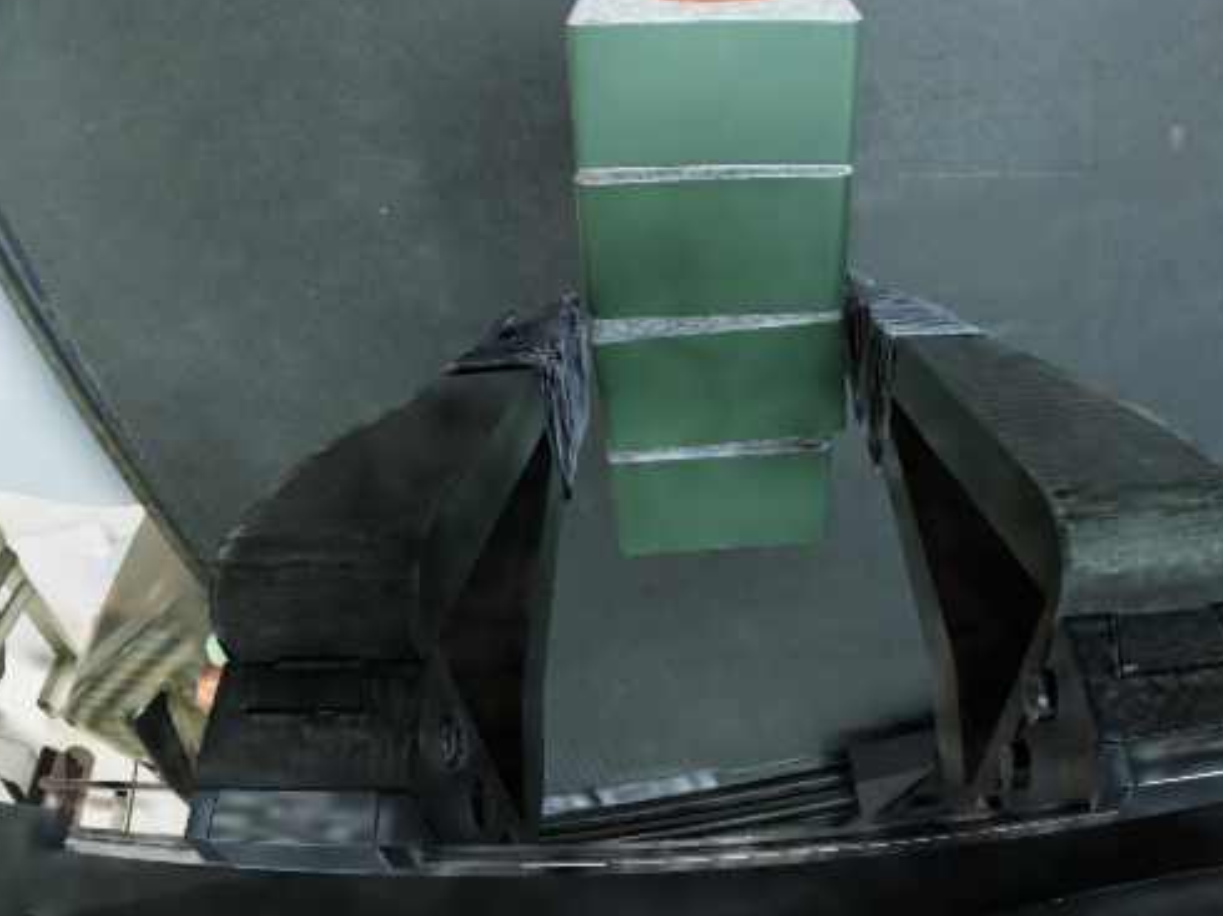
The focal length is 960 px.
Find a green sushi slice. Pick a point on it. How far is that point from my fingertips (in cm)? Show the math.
Where the fingertips would meet: pixel (715, 306), depth ≈ 14.7 cm
Green sushi slice: pixel (735, 360), depth ≈ 14.0 cm
Forward = object depth − fingertip depth = 14.0 − 14.7 = -0.7 cm
Right of the fingertips ≈ 0.3 cm
Down from the fingertips ≈ 0.9 cm
Total distance = √(forward² + right² + down²) = √((-0.7)² + 0.3² + 0.9²) = 1.2 cm
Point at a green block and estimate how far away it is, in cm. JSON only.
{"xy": [692, 58], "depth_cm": 11.1}
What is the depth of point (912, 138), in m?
0.246
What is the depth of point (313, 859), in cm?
6.4
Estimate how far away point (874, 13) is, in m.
0.223
